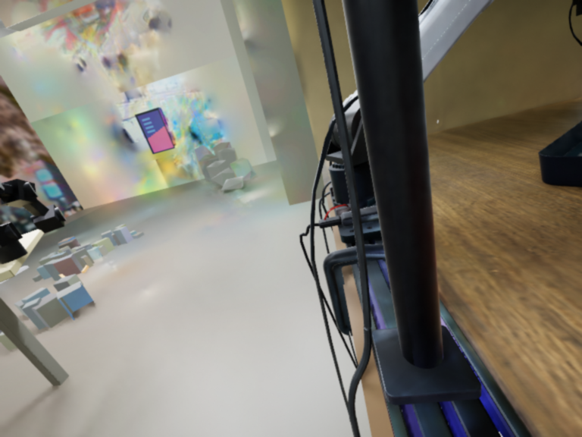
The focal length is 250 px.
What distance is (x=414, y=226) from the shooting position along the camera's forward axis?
0.109 meters

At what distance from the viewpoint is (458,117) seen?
32.07 inches

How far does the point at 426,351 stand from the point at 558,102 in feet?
3.466

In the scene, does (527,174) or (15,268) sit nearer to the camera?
(527,174)

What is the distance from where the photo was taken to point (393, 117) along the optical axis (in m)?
0.092

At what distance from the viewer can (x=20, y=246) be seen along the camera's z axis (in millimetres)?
788

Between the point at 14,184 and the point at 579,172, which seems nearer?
the point at 579,172

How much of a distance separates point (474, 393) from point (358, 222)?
10.6 cm

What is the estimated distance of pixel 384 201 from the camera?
110 mm

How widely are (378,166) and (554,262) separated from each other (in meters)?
0.242

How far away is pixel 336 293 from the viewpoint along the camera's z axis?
270 mm

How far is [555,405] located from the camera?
13.7cm

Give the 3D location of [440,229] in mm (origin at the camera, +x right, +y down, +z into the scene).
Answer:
(189, 14, 317)

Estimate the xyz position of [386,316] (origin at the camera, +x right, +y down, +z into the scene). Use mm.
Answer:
(74, 76, 195)

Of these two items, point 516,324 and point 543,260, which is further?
point 543,260

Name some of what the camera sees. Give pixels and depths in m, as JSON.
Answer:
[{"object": "thin black cable", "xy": [333, 91], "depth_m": 0.120}]

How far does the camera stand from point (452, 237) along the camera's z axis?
0.296 m

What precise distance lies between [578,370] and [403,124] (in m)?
0.188
